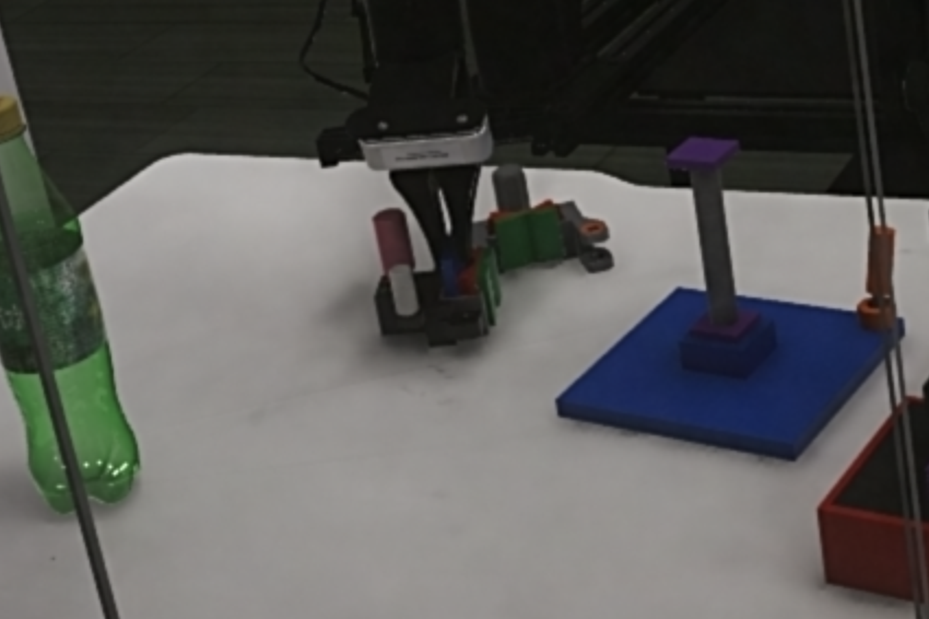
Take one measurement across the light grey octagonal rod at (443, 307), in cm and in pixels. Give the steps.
Physical span: about 7.3 cm
Endpoints: (376, 303), (487, 310)
Apparent span = sqrt((487 - 376)^2 + (310 - 303)^2) = 111 px
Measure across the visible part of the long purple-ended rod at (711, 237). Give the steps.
Physical span: about 11.5 cm
Endpoints: (700, 138), (724, 341)
Apparent span = sqrt((724 - 700)^2 + (341 - 138)^2) = 204 px
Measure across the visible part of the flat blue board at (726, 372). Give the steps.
Physical span: about 15.3 cm
Endpoints: (592, 365), (865, 381)
Apparent span = sqrt((865 - 592)^2 + (381 - 365)^2) = 273 px
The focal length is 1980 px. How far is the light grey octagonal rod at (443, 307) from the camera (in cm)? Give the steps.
Distance = focal length * physical span / apparent span = 1980 * 7.3 / 111 = 130.2 cm
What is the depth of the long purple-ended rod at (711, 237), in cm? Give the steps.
Distance = focal length * physical span / apparent span = 1980 * 11.5 / 204 = 111.6 cm
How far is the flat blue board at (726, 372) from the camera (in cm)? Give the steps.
Distance = focal length * physical span / apparent span = 1980 * 15.3 / 273 = 111.0 cm
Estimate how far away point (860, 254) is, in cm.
123.9
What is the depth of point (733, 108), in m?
1.560
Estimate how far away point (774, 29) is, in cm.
168.5
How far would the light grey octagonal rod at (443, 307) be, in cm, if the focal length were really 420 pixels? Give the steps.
Distance = focal length * physical span / apparent span = 420 * 7.3 / 111 = 27.6 cm
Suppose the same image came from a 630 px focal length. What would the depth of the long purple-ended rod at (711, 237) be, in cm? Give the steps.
Distance = focal length * physical span / apparent span = 630 * 11.5 / 204 = 35.5 cm
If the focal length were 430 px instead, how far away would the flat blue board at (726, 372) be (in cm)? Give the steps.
Distance = focal length * physical span / apparent span = 430 * 15.3 / 273 = 24.1 cm
